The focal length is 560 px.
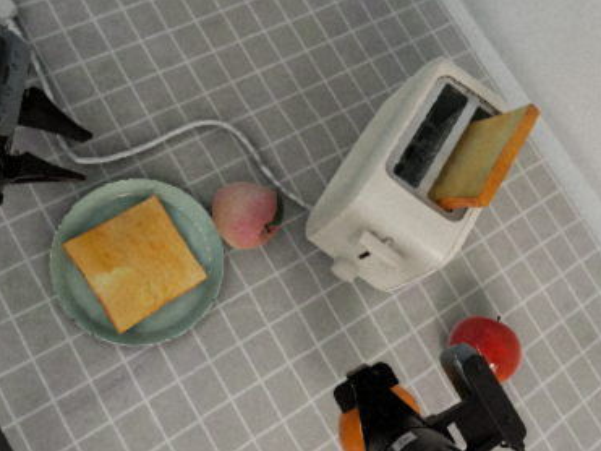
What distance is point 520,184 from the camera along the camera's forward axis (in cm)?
79.8

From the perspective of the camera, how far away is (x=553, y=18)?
2.486 feet

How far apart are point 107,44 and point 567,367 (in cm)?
71.0

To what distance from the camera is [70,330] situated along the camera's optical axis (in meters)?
0.580

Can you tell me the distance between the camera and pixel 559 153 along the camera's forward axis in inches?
32.83

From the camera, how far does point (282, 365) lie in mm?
638

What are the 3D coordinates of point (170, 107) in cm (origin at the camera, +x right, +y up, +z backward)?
(-15.9, 14.3, -67.6)

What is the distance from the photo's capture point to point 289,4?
76.2cm

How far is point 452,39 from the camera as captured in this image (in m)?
0.828

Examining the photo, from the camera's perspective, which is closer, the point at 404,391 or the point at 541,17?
the point at 404,391

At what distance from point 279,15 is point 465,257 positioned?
15.91 inches

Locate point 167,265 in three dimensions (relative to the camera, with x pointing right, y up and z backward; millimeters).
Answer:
(-146, -43, -606)

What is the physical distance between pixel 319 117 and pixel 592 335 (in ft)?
1.515

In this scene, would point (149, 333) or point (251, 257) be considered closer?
point (149, 333)

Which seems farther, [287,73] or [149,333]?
[287,73]

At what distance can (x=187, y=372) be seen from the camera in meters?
0.605

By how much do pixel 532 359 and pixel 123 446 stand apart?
507 millimetres
